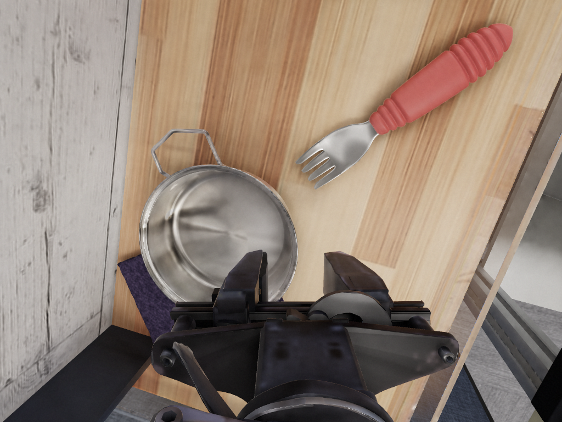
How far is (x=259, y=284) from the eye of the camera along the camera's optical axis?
0.455 ft

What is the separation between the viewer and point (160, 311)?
26.6cm

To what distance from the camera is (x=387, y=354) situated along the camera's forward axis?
11.2 centimetres

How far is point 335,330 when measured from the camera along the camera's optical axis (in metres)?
0.106

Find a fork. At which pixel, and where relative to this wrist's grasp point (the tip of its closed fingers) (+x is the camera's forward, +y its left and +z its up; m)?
(489, 48), offset (0.001, -0.103, 0.116)

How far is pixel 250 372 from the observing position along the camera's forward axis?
0.113m

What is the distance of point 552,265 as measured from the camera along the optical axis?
1.763 ft

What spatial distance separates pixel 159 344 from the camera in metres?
0.111

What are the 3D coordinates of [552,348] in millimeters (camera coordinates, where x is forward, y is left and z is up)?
(359, -291, -147)

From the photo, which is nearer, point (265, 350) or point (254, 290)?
point (265, 350)

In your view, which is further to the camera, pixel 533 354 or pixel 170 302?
pixel 533 354

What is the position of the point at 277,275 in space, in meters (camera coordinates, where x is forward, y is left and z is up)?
(0.236, 0.003, -0.045)

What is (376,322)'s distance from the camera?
0.120m

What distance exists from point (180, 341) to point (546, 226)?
61.0cm

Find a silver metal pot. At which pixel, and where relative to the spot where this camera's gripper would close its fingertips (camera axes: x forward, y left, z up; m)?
[177,245], offset (0.069, 0.084, 0.005)

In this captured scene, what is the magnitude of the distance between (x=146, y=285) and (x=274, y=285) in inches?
4.18

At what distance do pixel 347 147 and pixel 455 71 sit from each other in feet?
0.231

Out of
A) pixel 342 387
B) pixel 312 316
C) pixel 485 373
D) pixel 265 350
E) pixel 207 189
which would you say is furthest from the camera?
pixel 485 373

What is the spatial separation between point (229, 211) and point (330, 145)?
0.082m
